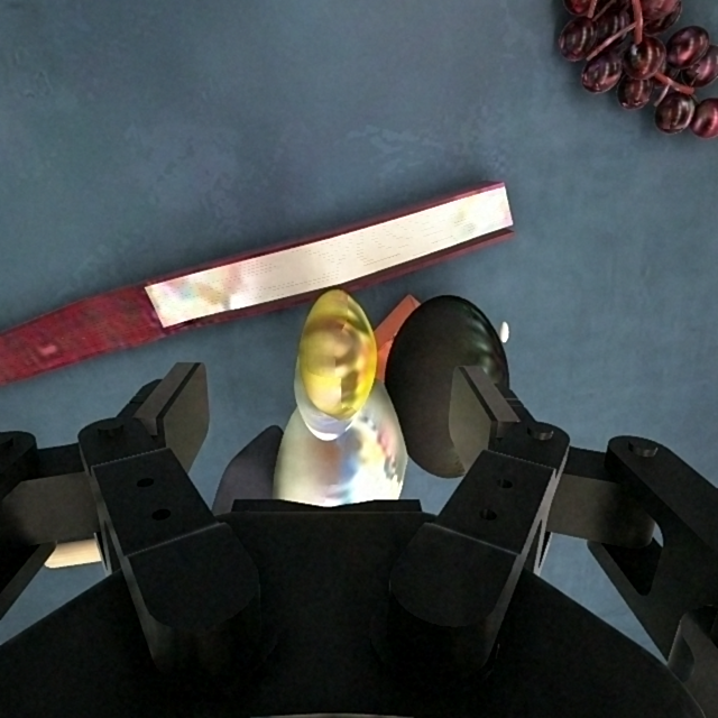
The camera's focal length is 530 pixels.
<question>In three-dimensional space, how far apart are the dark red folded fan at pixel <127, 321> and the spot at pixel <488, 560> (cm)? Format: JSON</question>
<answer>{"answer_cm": 27.6}</answer>
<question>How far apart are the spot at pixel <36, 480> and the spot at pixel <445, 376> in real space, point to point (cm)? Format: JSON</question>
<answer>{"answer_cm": 14.0}</answer>
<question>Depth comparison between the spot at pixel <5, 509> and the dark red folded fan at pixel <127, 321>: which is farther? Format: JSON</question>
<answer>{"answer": "dark red folded fan at pixel <127, 321>"}</answer>
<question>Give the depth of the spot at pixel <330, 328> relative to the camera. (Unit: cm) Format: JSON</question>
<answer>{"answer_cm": 13.6}</answer>
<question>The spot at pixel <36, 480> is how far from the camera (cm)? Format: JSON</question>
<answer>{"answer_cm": 9.7}</answer>
